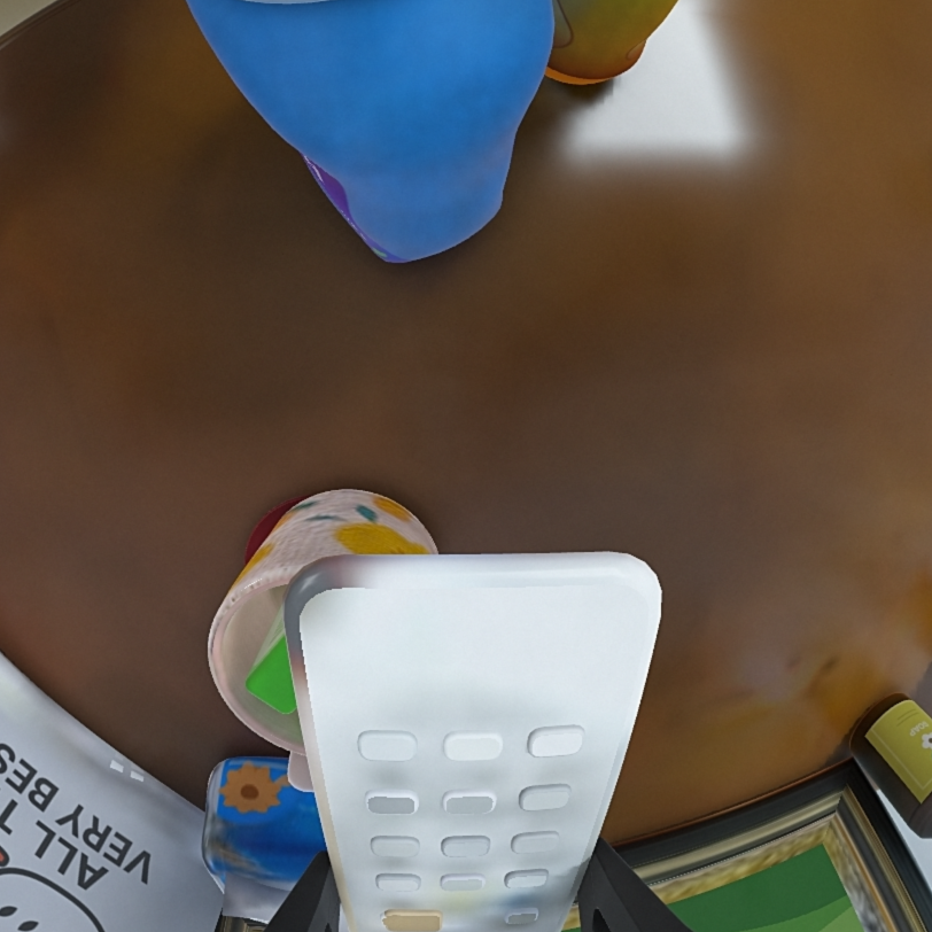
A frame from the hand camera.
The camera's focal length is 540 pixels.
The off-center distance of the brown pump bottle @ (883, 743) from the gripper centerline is 37cm to the right.
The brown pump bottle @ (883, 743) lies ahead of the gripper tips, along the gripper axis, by 16cm.
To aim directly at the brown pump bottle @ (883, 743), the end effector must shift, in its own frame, down.
